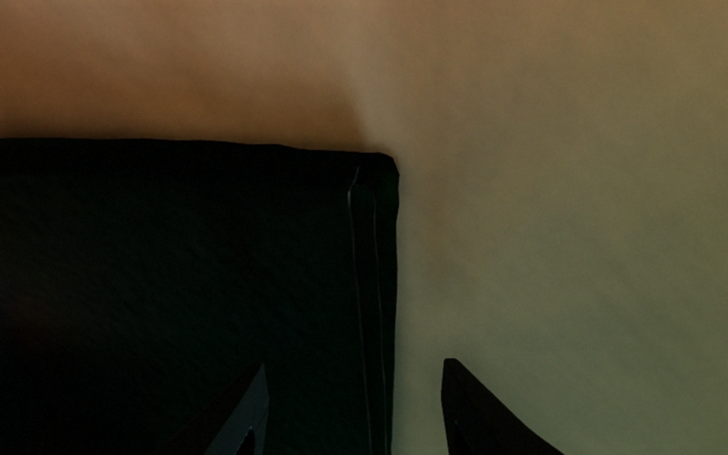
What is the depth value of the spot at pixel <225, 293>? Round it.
4 in
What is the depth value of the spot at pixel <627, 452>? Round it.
5 in
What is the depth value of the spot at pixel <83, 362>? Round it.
5 in
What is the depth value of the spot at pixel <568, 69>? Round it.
3 in
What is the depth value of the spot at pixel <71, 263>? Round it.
4 in
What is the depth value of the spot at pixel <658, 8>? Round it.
3 in
